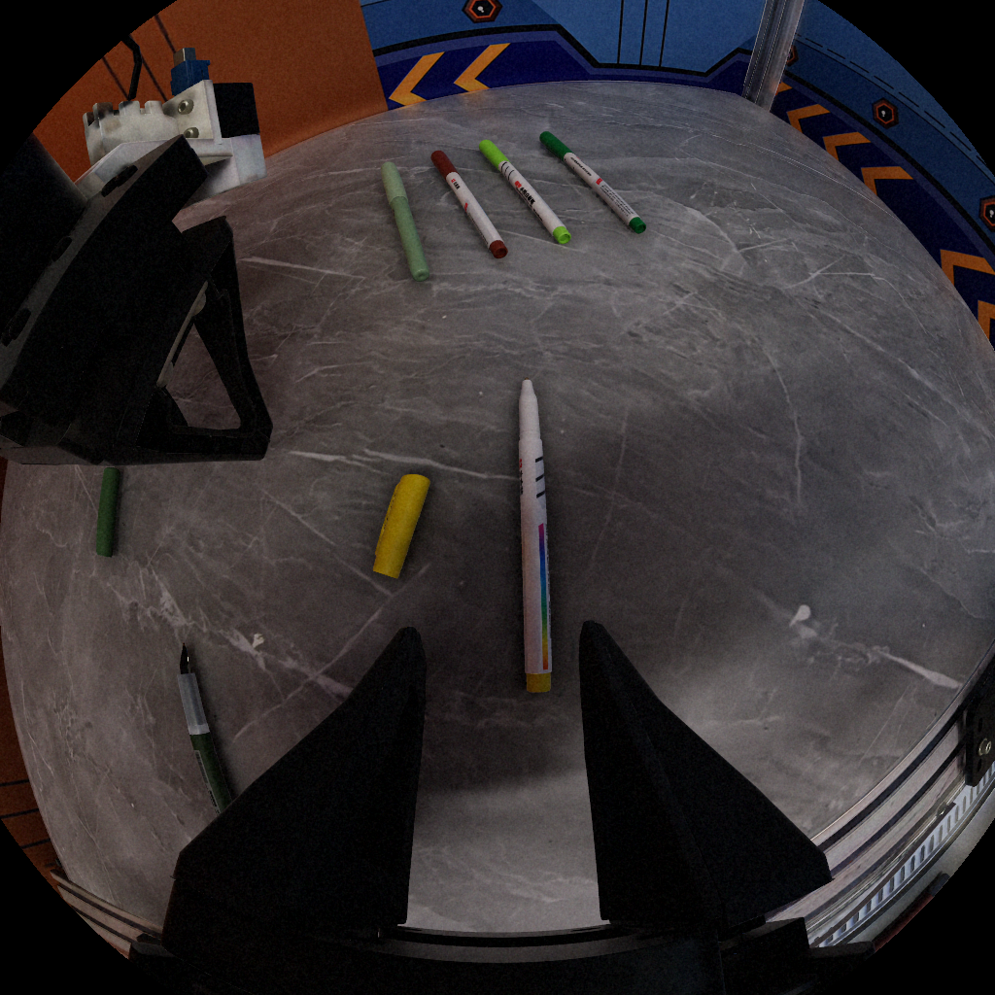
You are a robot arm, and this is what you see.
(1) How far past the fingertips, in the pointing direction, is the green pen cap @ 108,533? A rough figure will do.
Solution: about 3 inches
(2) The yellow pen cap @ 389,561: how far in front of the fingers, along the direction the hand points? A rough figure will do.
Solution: about 2 inches
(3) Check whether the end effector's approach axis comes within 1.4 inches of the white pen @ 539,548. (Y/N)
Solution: Y
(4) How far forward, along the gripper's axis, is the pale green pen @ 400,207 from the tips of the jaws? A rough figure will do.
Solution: about 8 inches
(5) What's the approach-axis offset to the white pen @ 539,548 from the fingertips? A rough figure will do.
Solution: about 2 inches
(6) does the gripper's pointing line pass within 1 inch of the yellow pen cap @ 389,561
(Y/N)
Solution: N
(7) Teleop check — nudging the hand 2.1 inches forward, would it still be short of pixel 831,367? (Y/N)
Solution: Y
